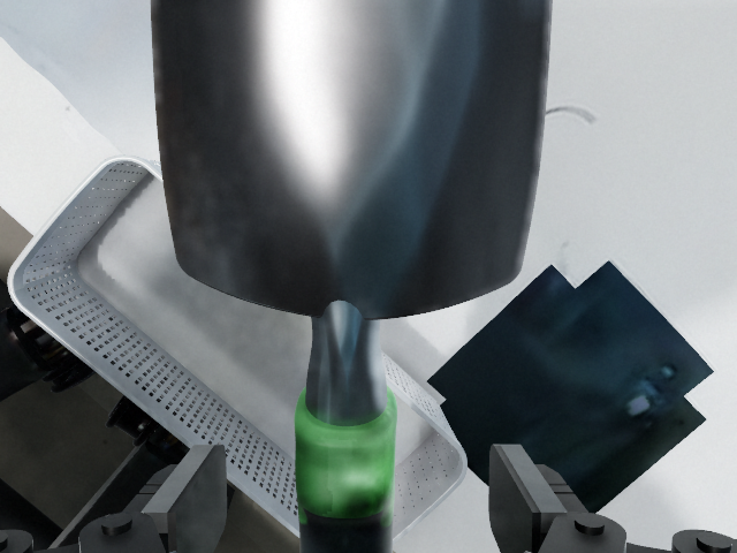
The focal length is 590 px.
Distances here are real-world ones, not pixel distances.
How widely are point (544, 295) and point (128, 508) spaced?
0.938 ft

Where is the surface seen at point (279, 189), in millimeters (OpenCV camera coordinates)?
(-17, -16, 110)

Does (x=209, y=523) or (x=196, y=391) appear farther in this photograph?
(x=196, y=391)

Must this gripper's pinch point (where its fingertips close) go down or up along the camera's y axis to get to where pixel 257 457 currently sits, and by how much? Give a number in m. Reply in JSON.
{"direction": "down", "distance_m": 0.054}

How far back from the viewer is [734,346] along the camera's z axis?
1.207 ft

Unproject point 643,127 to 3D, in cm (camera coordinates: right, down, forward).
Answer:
(15.6, -8.5, 33.7)

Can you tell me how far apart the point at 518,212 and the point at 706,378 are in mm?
321

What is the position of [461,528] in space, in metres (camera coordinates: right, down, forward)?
(0.062, 0.167, 0.393)

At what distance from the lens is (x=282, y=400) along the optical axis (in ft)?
1.203

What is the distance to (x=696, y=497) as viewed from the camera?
1.284 feet

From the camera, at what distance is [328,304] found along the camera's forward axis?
118mm

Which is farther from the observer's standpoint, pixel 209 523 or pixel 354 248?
pixel 209 523

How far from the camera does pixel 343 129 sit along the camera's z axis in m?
0.104

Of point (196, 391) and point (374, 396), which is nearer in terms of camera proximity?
point (374, 396)

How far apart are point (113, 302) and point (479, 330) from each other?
22.0cm

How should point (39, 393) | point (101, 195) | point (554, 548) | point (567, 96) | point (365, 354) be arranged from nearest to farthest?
point (554, 548) → point (365, 354) → point (101, 195) → point (567, 96) → point (39, 393)

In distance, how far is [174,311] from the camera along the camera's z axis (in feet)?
1.156

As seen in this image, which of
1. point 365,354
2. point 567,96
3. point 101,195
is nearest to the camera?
point 365,354

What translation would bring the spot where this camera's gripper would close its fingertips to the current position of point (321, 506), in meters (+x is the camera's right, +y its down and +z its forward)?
(-0.008, -0.001, -0.017)

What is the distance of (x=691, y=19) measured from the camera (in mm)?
324

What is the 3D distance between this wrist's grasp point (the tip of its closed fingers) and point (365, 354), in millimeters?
44

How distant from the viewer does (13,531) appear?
0.102m

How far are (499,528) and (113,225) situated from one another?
0.283 metres

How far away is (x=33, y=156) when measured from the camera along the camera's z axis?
13.14 inches

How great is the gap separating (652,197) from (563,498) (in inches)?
10.66

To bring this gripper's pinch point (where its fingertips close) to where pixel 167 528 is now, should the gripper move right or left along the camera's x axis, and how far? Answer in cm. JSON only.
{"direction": "left", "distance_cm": 3.5}

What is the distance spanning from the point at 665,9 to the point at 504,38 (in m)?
0.281
